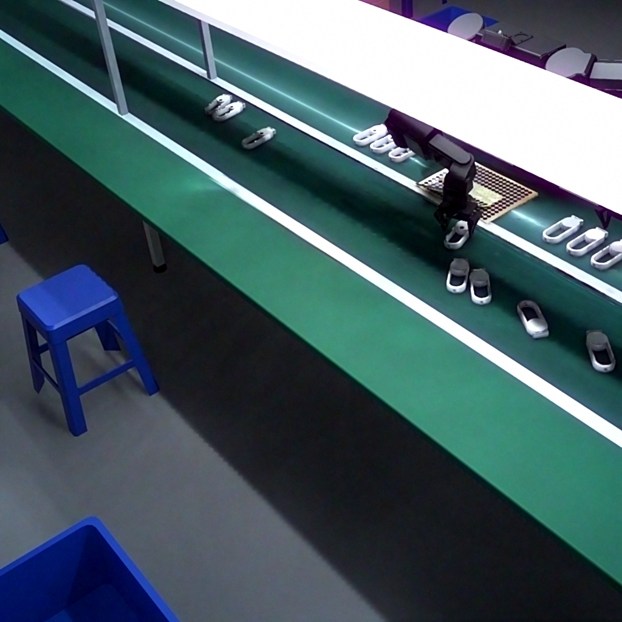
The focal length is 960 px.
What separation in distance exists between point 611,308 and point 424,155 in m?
0.720

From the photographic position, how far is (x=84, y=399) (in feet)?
11.827

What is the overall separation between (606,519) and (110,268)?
2.766 metres

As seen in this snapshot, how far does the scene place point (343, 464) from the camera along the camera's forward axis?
323.0 centimetres

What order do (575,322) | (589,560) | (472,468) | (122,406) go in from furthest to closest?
(122,406) → (575,322) → (472,468) → (589,560)

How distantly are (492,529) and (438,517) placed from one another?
172 mm

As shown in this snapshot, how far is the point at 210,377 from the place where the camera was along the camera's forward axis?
11.924 feet

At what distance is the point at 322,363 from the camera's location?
363.7 cm

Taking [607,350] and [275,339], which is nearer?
[607,350]

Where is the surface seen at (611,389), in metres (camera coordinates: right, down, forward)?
(0.732, 0.192, 2.346)

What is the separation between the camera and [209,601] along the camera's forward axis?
285.8cm

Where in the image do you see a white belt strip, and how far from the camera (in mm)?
(191,67), 4035 mm

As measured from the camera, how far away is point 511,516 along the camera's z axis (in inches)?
118.01

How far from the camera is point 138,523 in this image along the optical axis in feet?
10.213

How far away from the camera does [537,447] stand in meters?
2.211

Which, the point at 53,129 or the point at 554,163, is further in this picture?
the point at 53,129

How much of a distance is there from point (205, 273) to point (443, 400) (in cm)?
200.3

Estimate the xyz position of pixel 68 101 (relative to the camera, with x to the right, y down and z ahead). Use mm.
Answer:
(-982, -849, 3897)
